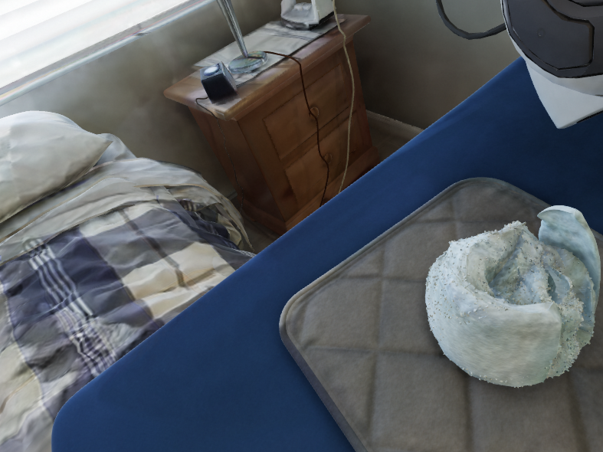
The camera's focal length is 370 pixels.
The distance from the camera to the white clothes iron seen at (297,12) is 53.2 in.
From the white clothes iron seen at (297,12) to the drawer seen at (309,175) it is 22.1 in.
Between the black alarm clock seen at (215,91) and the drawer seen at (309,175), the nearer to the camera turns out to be the black alarm clock.
